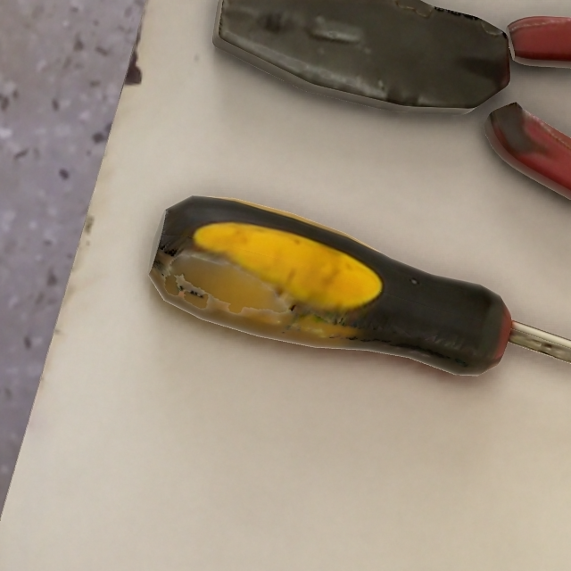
How far does point column 217, row 291 lie from the point of view of this shot?
A. 998 millimetres B. 538 millimetres C. 290 millimetres D. 1853 millimetres
-> B
Depth reading at point column 310, row 50?
A. 804 millimetres B. 566 millimetres C. 1143 millimetres
-> B
I want to know how far point column 264, row 28 is from the camera.
A. 564 millimetres B. 1798 millimetres C. 1007 millimetres
-> A
If you stretched a string from point column 276, row 268 straight to point column 310, row 50, how long would it be?
A. 43 millimetres B. 67 millimetres
-> B
How far into the scene is point column 300, row 49, counting from the camera?
A. 5176 millimetres B. 2474 millimetres C. 565 millimetres D. 1182 millimetres
-> C
Please report the distance between the lens and point column 268, row 218.
A. 359 millimetres B. 821 millimetres C. 543 millimetres D. 238 millimetres
-> C
